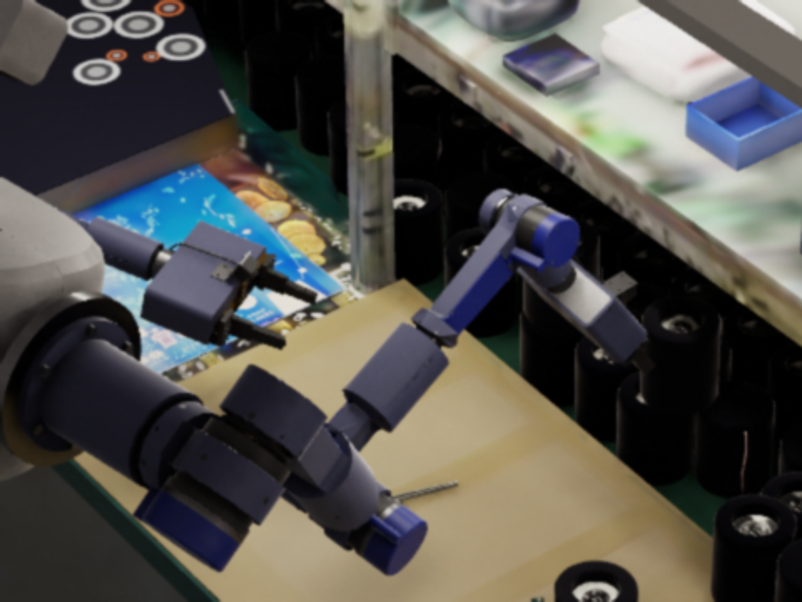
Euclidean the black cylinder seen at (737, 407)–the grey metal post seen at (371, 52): 0.6m
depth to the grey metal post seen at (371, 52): 3.6m
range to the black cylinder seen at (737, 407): 3.5m
